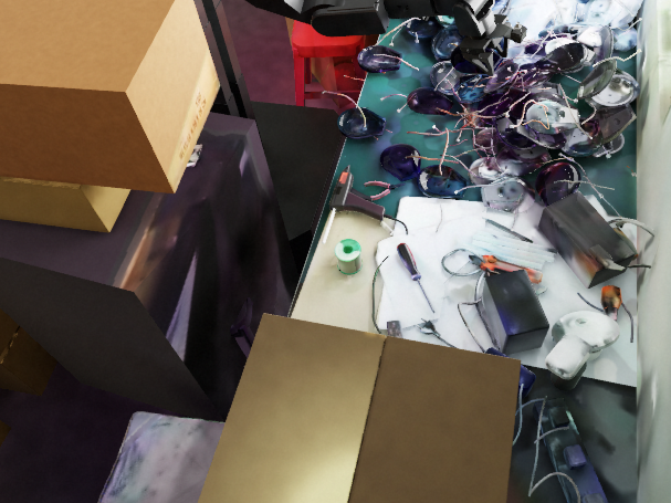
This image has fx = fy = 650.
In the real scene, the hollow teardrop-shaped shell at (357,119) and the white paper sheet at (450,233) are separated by 0.41 m, point to point.
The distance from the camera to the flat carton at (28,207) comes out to 1.39 m.
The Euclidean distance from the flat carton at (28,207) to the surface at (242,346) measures 0.69 m.
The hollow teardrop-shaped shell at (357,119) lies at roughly 1.65 m from the camera.
